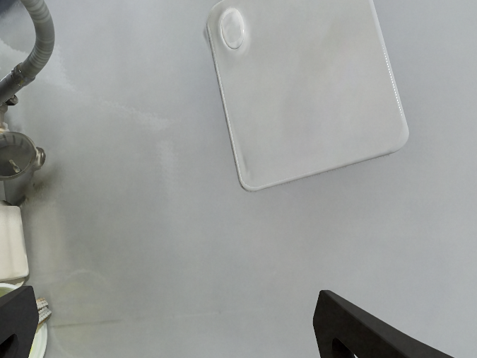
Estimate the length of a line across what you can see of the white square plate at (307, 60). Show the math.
True size ≈ 13.3 cm
Opposite edges: (219, 85), (383, 40)
Apparent size = √((383 - 219)² + (85 - 40)²) = 170 px
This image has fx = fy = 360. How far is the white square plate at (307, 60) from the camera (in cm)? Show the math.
Distance from the camera = focal length × true size / apparent size = 360 × 13.3 / 170 = 28.2 cm
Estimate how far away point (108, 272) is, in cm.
41.6
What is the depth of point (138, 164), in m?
0.392
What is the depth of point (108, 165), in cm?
41.6
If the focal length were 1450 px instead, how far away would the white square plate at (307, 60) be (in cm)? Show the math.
Distance from the camera = focal length × true size / apparent size = 1450 × 13.3 / 170 = 113.4 cm
